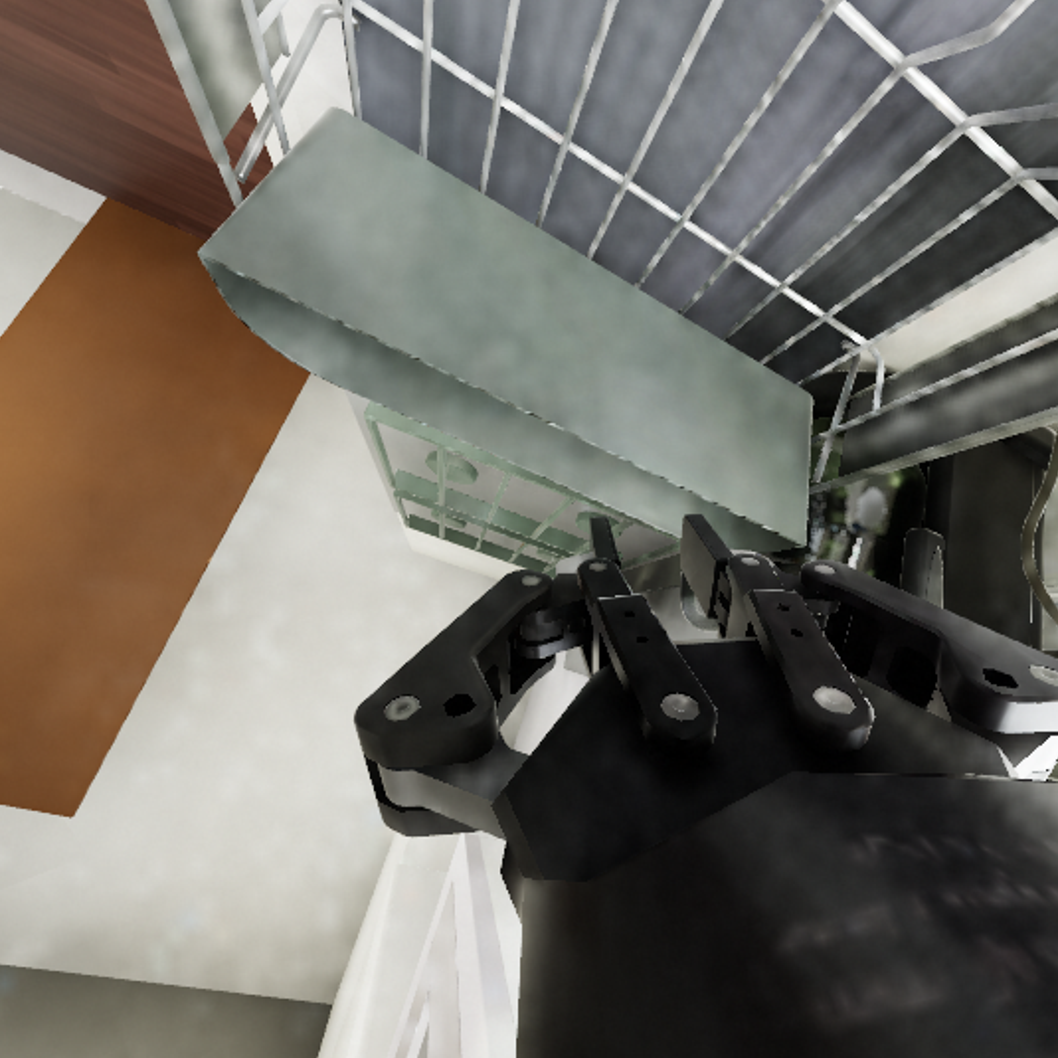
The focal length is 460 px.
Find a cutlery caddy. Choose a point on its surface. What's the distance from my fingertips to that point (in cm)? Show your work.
Where the fingertips would meet: pixel (645, 540), depth ≈ 17.4 cm
Cutlery caddy: pixel (341, 220), depth ≈ 19.9 cm
Ahead = object depth - fingertip depth = 19.9 - 17.4 = 2.5 cm
Right of the fingertips ≈ -12.7 cm
Down from the fingertips ≈ -13.8 cm
Distance = sqrt(ahead^2 + right^2 + down^2) = sqrt(2.5^2 + (-12.7)^2 + (-13.8)^2) = 18.9 cm
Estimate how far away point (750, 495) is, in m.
0.255
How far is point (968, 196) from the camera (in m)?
0.198
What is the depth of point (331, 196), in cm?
19.9
